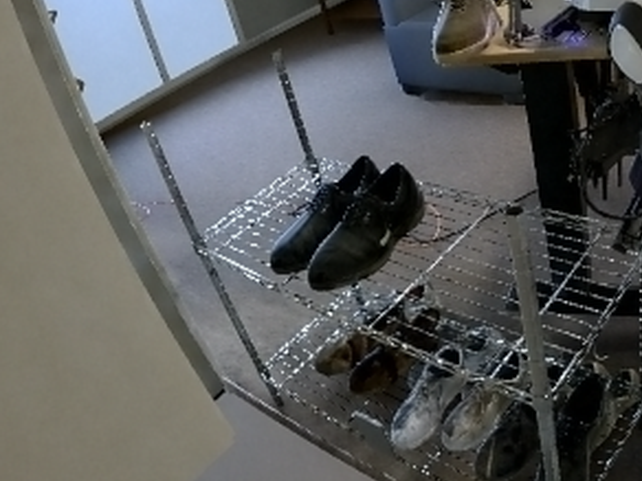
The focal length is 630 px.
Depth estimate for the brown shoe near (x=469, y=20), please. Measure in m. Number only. 1.11
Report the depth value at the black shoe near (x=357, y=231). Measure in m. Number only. 1.14
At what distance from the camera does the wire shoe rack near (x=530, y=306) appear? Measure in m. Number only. 0.71
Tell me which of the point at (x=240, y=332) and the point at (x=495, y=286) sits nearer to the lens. point at (x=240, y=332)
